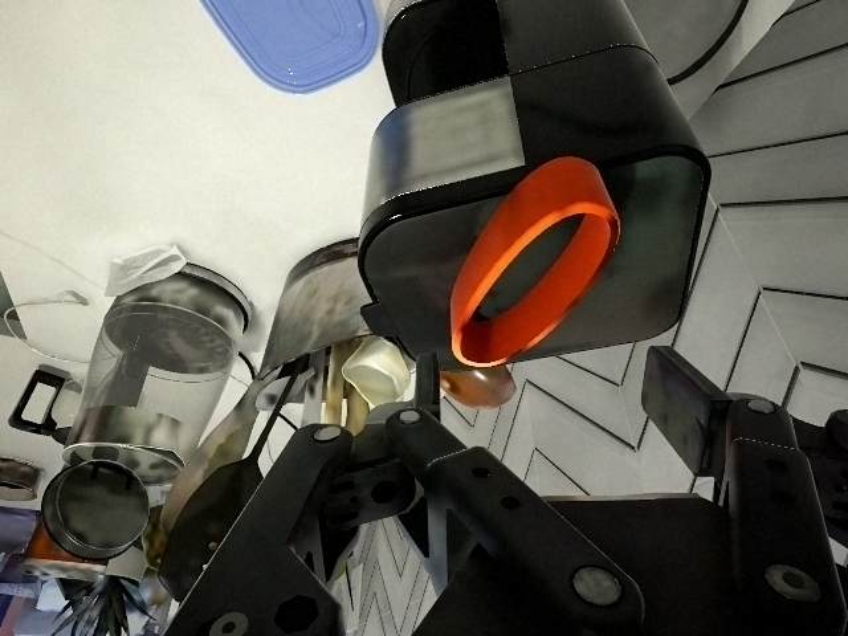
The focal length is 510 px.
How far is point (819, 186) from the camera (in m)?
0.334
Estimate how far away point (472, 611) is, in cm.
7.2
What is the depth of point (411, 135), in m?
0.254
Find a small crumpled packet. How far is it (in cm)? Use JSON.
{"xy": [134, 274], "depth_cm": 61.1}
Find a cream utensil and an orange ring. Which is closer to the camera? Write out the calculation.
Cream utensil: pixel (371, 380), depth ≈ 51.8 cm
Orange ring: pixel (529, 200), depth ≈ 20.1 cm
Compare the depths: 20.1 < 51.8
Closer: orange ring
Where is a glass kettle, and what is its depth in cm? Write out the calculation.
Position in the image: (130, 400)
Endpoints: (85, 560), (193, 278)
Apparent span = √((193 − 85)² + (560 − 278)²) = 302 px
Actual span ≈ 30.6 cm
Distance = focal length × actual span ÷ apparent span = 510 × 30.6 ÷ 302 = 51.7 cm
